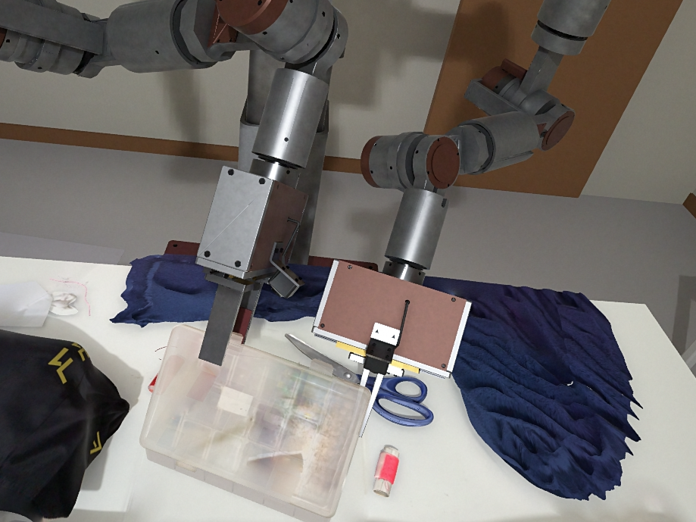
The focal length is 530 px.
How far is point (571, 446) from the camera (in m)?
0.589
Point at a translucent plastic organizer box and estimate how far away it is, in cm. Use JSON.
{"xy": [253, 434], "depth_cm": 51.0}
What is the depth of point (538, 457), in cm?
58.1
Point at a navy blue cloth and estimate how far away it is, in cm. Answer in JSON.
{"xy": [565, 328], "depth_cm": 74.6}
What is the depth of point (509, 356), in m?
0.677
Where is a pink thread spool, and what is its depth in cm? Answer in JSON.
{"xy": [385, 474], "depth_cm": 56.0}
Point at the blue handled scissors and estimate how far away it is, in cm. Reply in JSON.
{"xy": [385, 393], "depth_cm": 63.8}
